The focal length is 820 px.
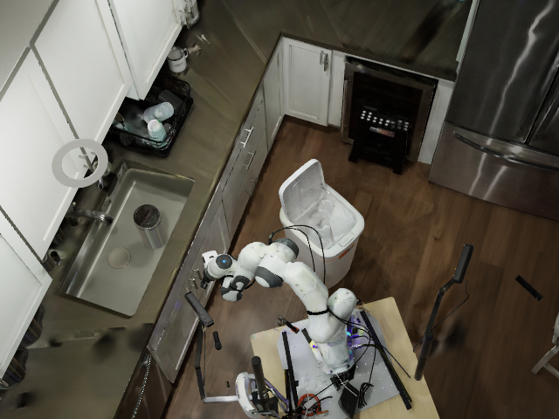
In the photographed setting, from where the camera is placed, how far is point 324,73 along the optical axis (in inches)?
173.65

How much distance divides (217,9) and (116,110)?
123.0 centimetres

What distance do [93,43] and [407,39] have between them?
5.975 feet

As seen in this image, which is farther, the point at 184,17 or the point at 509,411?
the point at 509,411

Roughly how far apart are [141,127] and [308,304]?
1312mm

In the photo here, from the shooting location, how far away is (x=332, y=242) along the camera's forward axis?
419.6 centimetres

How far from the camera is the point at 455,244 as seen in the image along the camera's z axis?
4669 mm

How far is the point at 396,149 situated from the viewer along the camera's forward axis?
4.691m

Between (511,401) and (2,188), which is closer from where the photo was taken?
(2,188)

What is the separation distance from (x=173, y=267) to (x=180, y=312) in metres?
0.400

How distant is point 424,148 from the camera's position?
187.52 inches

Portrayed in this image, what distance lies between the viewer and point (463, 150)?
4380mm

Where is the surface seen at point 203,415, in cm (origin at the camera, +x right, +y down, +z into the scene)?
(-39.9, 107.8, 428.4)

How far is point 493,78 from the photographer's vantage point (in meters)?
3.766

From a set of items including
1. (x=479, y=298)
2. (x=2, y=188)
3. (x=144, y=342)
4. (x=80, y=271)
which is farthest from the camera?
(x=479, y=298)

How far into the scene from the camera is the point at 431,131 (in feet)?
15.034

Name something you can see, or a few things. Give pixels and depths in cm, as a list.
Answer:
- black step stool (377, 128): 459.6 cm
- wine cooler door (417, 99): 430.7 cm
- corner cabinet door (311, 104): 473.9 cm
- refrigerator freezer drawer (514, 179): 444.3 cm

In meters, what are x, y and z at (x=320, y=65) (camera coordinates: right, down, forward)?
(0.221, -0.766, 4.374)
